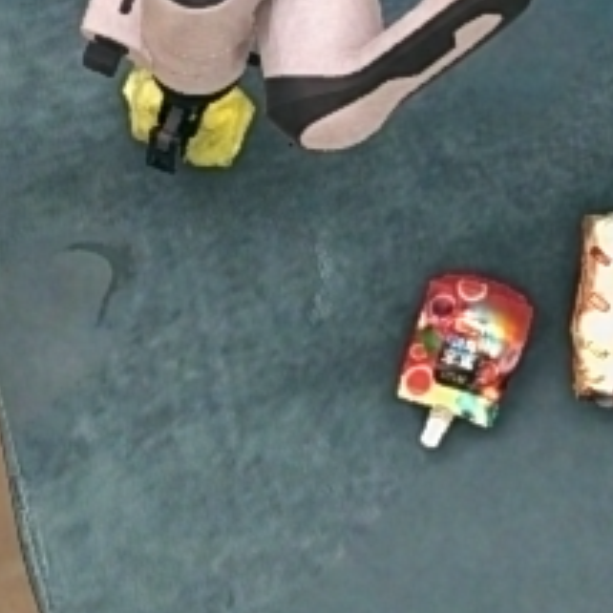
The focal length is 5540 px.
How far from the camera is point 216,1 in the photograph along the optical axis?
13.654 feet

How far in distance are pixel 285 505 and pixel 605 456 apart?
0.859ft

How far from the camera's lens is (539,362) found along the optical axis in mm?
4477

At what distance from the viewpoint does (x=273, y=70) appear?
4202 mm

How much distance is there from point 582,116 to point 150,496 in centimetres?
48.0

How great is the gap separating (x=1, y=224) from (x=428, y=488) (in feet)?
1.339

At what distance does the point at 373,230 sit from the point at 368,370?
0.392 feet

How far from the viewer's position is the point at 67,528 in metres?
4.422

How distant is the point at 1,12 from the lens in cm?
455.0

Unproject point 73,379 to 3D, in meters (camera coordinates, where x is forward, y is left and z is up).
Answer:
(4.459, 0.188, -0.059)

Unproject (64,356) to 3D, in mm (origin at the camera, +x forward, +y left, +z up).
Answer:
(4464, 195, -40)

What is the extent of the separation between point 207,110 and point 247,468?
0.960 ft

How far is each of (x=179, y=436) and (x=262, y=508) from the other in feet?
0.292

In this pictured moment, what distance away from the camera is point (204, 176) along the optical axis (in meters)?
4.514

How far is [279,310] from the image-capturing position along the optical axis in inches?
176.45

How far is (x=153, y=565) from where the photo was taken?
4.415 m

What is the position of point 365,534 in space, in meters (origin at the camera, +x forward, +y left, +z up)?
(4.429, -0.047, -0.182)

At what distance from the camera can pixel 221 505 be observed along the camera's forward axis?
4432 millimetres
